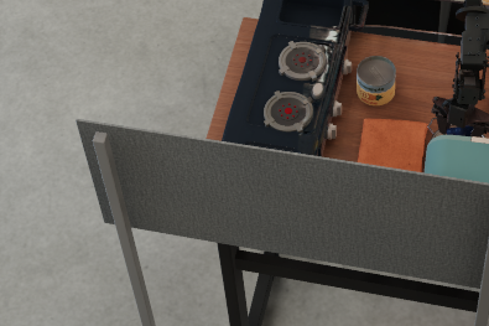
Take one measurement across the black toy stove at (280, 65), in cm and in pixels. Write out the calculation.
Physical size ≈ 16.7 cm
Edge pixels: (247, 57), (341, 80)
Apparent size = √((341 − 247)² + (80 − 57)²) = 97 px
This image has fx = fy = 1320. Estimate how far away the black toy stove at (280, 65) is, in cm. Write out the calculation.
Distance from the camera = focal length × physical size ÷ apparent size = 1320 × 16.7 ÷ 97 = 227.3 cm
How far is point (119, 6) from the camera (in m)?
3.349
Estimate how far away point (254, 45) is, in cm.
229.1
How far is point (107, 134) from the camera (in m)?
2.043
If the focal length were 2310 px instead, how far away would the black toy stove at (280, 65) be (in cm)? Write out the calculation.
Distance from the camera = focal length × physical size ÷ apparent size = 2310 × 16.7 ÷ 97 = 397.7 cm
